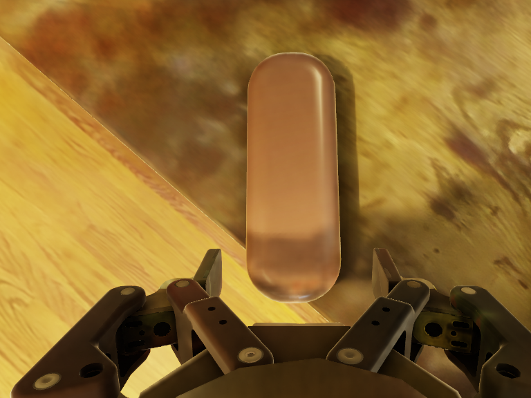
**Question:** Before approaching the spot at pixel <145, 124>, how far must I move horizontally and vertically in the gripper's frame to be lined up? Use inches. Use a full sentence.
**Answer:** The alignment correction needed for the spot at pixel <145, 124> in gripper coordinates is 3.6in left and 2.5in up.

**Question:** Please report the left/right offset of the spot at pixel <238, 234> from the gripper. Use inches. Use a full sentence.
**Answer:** To be in line with the spot at pixel <238, 234>, the fingertips should slide 1.3in left.

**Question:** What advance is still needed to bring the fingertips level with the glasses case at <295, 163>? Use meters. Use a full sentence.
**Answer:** Moving straight along its axis, the tool tip reaches the level of the glasses case at <295, 163> after 0.022m.

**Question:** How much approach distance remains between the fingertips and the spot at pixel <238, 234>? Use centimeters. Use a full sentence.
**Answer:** Measured along the approach axis, the fingertips are short of the spot at pixel <238, 234> by 3.3cm.

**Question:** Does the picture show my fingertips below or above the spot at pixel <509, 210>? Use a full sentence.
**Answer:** The fingertips appear below the spot at pixel <509, 210> in the picture.

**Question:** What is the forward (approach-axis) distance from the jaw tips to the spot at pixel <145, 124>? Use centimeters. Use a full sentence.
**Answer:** In the gripper's forward direction, the gap from the tips to the spot at pixel <145, 124> measures 6.3cm.

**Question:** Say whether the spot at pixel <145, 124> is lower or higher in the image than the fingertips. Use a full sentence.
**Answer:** In the image, the spot at pixel <145, 124> appears higher than the fingertips.

